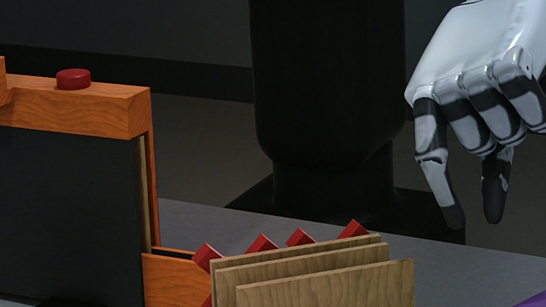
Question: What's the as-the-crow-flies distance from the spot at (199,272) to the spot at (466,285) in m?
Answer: About 0.21 metres, straight-line.

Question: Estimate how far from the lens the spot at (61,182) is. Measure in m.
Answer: The camera is 1.21 metres from the spot at (61,182).

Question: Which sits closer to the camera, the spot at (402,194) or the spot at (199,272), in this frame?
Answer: The spot at (199,272) is closest.

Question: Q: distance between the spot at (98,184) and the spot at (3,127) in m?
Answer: That's roughly 0.09 metres.

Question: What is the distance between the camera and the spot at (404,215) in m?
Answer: 1.71 metres from the camera.

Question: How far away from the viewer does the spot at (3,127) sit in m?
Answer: Roughly 1.22 metres from the viewpoint.

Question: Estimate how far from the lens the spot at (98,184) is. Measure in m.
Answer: It's roughly 1.19 metres from the lens.

